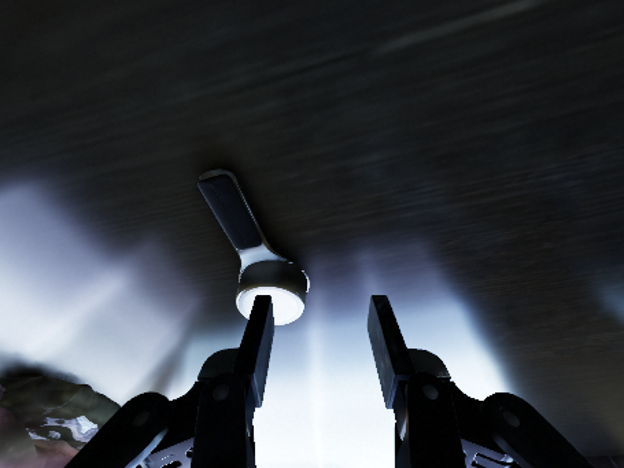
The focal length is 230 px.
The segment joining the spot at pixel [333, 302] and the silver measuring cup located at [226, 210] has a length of 5 in.
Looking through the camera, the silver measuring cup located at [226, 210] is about 6 in away.
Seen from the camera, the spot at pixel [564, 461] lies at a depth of 2 in.
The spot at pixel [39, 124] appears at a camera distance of 5 in.
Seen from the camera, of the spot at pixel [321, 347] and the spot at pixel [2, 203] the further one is the spot at pixel [321, 347].
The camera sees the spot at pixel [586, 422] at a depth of 15 in.
